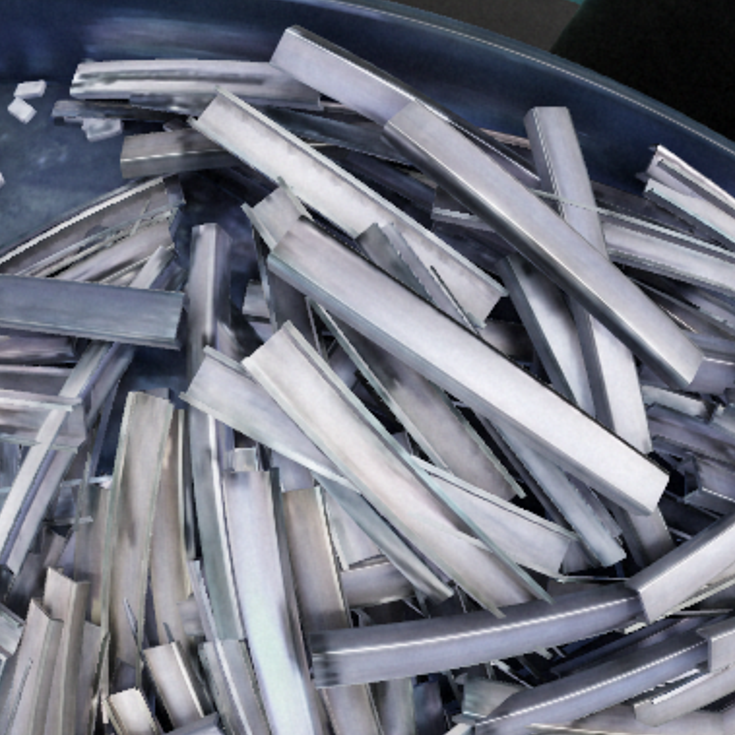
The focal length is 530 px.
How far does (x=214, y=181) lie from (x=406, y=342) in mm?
82

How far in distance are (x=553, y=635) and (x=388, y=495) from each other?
0.139 ft

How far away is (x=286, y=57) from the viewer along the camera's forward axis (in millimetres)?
98

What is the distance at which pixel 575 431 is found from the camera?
0.081 m

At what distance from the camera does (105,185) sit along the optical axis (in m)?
0.132

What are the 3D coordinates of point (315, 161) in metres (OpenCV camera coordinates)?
(-0.013, -0.043, 0.106)

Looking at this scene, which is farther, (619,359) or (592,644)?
(592,644)

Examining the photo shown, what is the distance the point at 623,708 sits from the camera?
9.0 centimetres

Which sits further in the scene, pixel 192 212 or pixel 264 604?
pixel 192 212

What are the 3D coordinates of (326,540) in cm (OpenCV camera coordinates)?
(-0.9, 3.3, 9.8)

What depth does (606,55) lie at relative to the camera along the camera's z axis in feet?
0.766

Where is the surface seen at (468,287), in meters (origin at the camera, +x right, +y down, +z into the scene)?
(0.021, -0.017, 0.111)

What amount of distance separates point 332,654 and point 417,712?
1.85 inches

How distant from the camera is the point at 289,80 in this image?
0.365 ft

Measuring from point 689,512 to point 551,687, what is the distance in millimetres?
62

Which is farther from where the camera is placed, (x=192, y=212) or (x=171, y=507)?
(x=192, y=212)

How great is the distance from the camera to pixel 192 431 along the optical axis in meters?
0.094

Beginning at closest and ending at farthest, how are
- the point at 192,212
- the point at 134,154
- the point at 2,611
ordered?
the point at 2,611 < the point at 134,154 < the point at 192,212

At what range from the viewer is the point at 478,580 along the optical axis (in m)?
0.089

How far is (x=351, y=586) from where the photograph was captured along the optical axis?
0.333ft

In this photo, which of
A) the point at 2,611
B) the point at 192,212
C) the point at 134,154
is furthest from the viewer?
the point at 192,212

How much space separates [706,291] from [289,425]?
117 mm

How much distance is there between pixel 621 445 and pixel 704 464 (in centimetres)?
3.6
